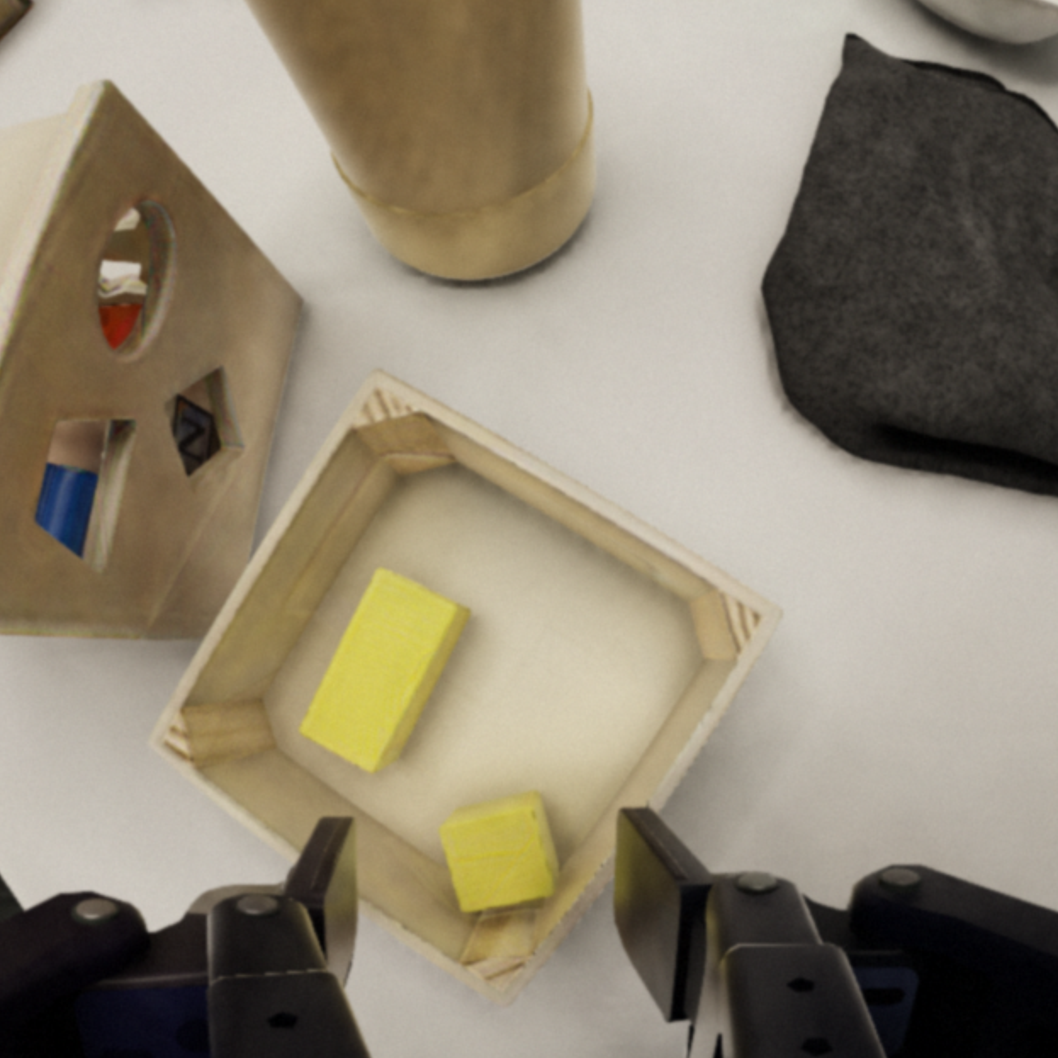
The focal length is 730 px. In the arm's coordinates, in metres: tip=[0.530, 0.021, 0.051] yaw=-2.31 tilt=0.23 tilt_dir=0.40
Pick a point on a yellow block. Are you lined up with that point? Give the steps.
Yellow block: at (389, 686)
Going straight down, the gripper lands at: (535, 762)
Gap right in the picture ≈ -0.043 m
Gap up in the picture ≈ 0.027 m
Picture right, in the arm's axes = (cos(yaw), sin(yaw)) = (cos(-2.31), sin(-2.31)) = (-0.674, -0.739)
Picture up, in the arm's axes = (-sin(yaw), cos(yaw)) = (0.739, -0.674)
Move = gap right · picture right + gap up · picture up = -0.043 · (-0.674, -0.739) + 0.027 · (0.739, -0.674) = (0.049, 0.014) m
Target = tip + move = (0.530, 0.021) + (0.049, 0.014) = (0.579, 0.035) m
Length of the move = √(0.049² + 0.014²) = 0.051 m
Lined up (within 0.02 m)? 0.051 ≥ 0.02, so no
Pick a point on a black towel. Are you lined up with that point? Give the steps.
Black towel: at (1024, 316)
Going straight down, the gripper lands at: (535, 762)
Gap right in the picture ≈ 0.169 m
Gap up in the picture ≈ 0.138 m
Picture right, in the arm's axes = (cos(yaw), sin(yaw)) = (cos(-2.31), sin(-2.31)) = (-0.674, -0.739)
Picture up, in the arm's axes = (-sin(yaw), cos(yaw)) = (0.739, -0.674)
Move = gap right · picture right + gap up · picture up = 0.169 · (-0.674, -0.739) + 0.138 · (0.739, -0.674) = (-0.012, -0.218) m
Target = tip + move = (0.530, 0.021) + (-0.012, -0.218) = (0.518, -0.197) m
Length of the move = √((-0.012)² + (-0.218)²) = 0.218 m
Lined up (within 0.02 m)? 0.218 ≥ 0.02, so no
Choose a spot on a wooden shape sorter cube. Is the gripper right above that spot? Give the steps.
Wooden shape sorter cube: at (21, 313)
Going straight down, the gripper lands at: (535, 762)
Gap right in the picture ≈ -0.100 m
Gap up in the picture ≈ 0.111 m
Picture right, in the arm's axes = (cos(yaw), sin(yaw)) = (cos(-2.31), sin(-2.31)) = (-0.674, -0.739)
Picture up, in the arm's axes = (-sin(yaw), cos(yaw)) = (0.739, -0.674)
Move = gap right · picture right + gap up · picture up = -0.100 · (-0.674, -0.739) + 0.111 · (0.739, -0.674) = (0.149, -0.001) m
Target = tip + move = (0.530, 0.021) + (0.149, -0.001) = (0.679, 0.020) m
Length of the move = √(0.149² + (-0.001)²) = 0.149 m
Lined up (within 0.02 m)? 0.149 ≥ 0.02, so no
